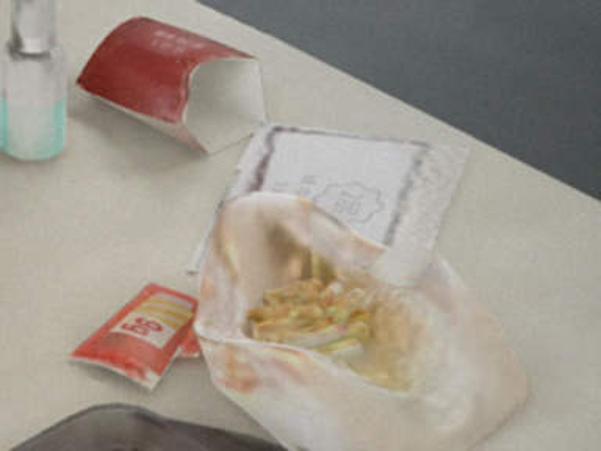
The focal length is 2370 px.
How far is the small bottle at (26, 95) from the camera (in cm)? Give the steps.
Physical size ≈ 3.8 cm
Edge pixels: (0, 95), (65, 95)
Size in pixels = 65 - 0 = 65 px
Depth = focal length · physical size / size in pixels = 2370 · 3.8 / 65 = 138.6 cm
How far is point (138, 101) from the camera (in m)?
1.421
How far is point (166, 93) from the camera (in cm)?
140.4
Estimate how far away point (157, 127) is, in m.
1.437
